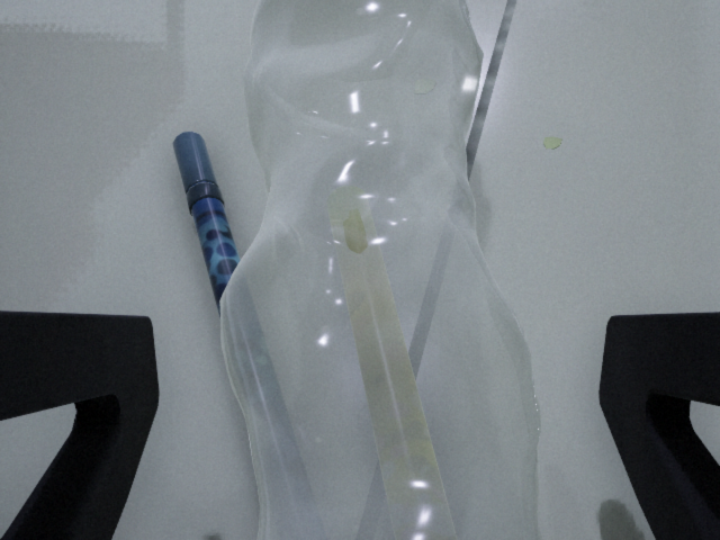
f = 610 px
depth reading for the blue pencil at (219, 270) - 13.6 centimeters
distance camera to the spot at (615, 378) - 8.8 centimeters
the spot at (655, 439) distance from lens - 7.8 centimeters
depth to the spot at (51, 321) - 6.3 centimeters
